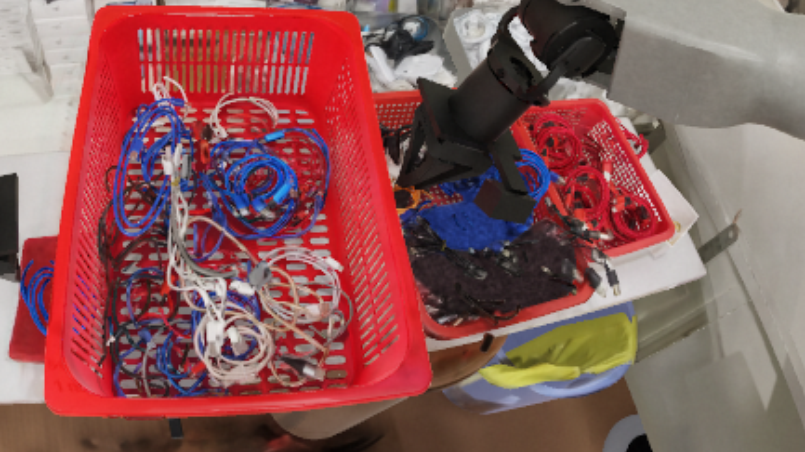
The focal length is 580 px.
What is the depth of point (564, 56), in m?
0.414
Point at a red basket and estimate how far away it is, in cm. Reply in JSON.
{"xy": [103, 106], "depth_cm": 53.8}
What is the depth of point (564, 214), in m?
0.594
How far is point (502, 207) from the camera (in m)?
0.440
